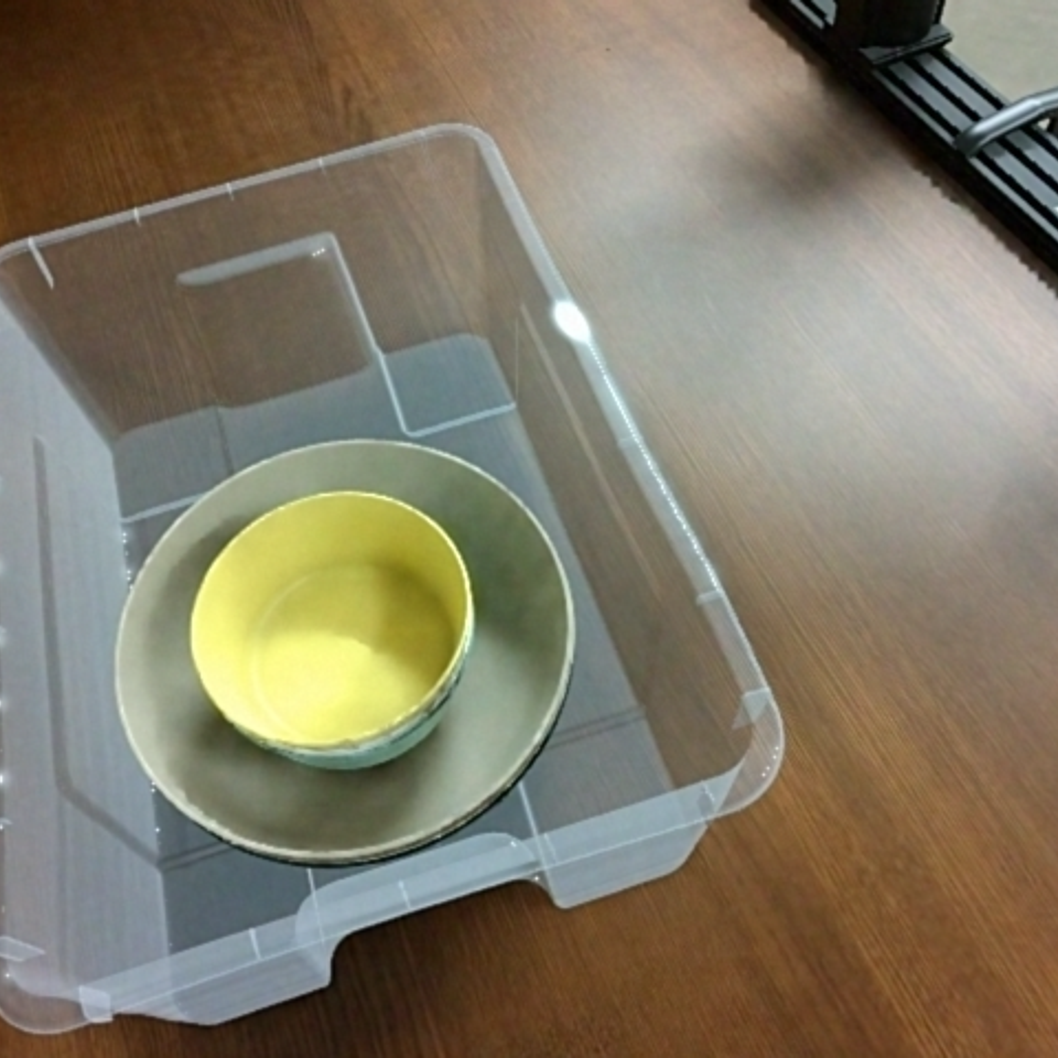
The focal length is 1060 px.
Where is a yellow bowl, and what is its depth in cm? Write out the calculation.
Position in the image: (274, 651)
Edges: (205, 577), (456, 661)
Apparent size = √((456 − 205)² + (661 − 577)²) = 265 px
Actual size ≈ 11.7 cm
Distance = focal length × actual size / apparent size = 1060 × 11.7 / 265 = 46.8 cm
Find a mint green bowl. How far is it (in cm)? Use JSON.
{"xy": [366, 754], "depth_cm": 43.3}
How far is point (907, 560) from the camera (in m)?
0.539
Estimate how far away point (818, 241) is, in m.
0.672
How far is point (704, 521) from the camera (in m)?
0.566
